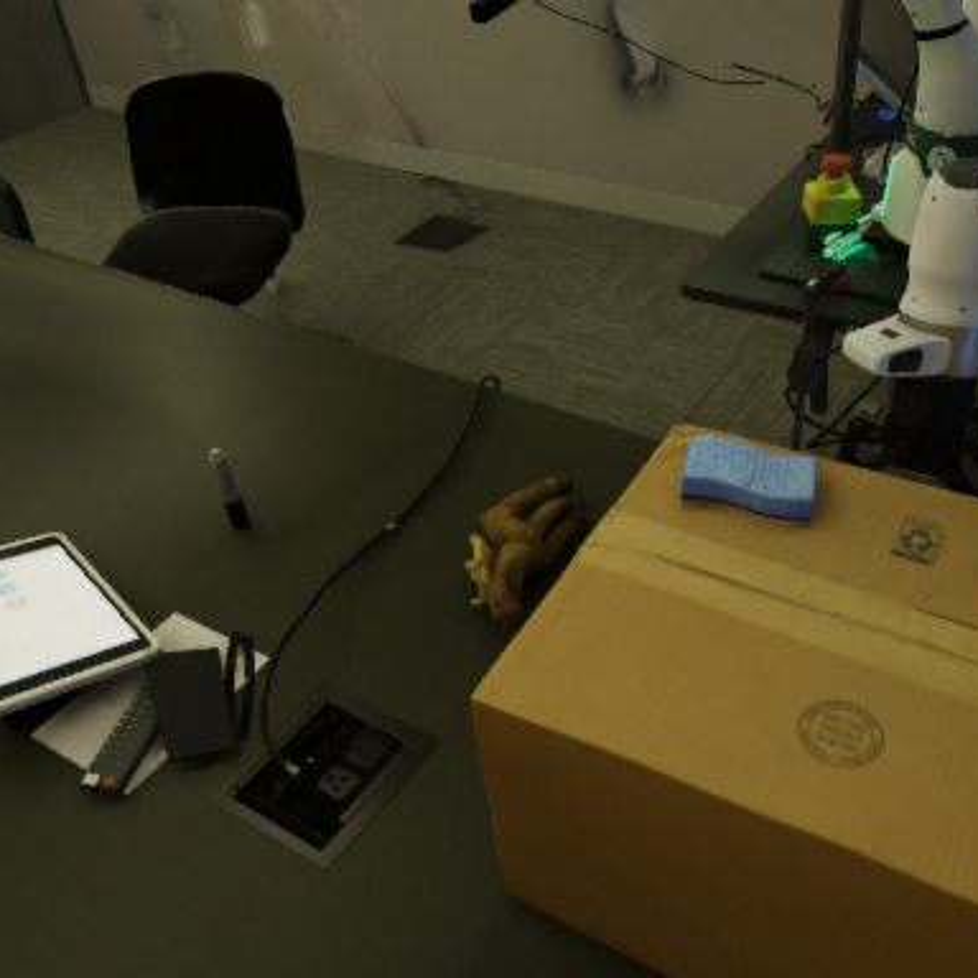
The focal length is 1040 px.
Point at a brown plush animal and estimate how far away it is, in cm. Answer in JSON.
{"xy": [510, 531], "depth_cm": 114.9}
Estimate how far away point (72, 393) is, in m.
1.54
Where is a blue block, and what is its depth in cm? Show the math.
Pixel: (719, 469)
Opposite edges: (685, 465), (814, 491)
Span in pixels = √((814 - 685)² + (491 - 465)²) = 132 px
Real span ≈ 10.5 cm
Depth = focal length · real span / span in pixels = 1040 · 10.5 / 132 = 82.7 cm
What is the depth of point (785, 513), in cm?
82.8
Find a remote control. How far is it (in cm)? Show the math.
Pixel: (128, 752)
Opposite edges: (97, 791), (153, 708)
Span in pixels = √((153 - 97)² + (791 - 708)²) = 100 px
Real span ≈ 9.4 cm
Depth = focal length · real span / span in pixels = 1040 · 9.4 / 100 = 97.8 cm
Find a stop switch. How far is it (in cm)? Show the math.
Pixel: (836, 202)
Opposite edges: (830, 152), (830, 233)
Span in pixels = 233 - 152 = 81 px
Real span ≈ 10.0 cm
Depth = focal length · real span / span in pixels = 1040 · 10.0 / 81 = 128.4 cm
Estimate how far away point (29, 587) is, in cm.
113.3
